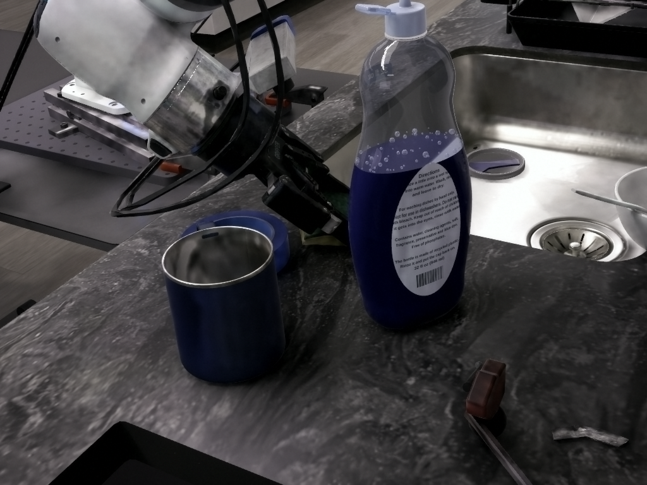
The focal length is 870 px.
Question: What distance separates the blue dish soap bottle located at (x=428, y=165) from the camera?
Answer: About 66.4 cm from the camera.

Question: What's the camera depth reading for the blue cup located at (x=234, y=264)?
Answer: It's 73.4 cm away.

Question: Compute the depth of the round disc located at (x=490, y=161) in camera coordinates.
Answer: Around 130.3 cm.

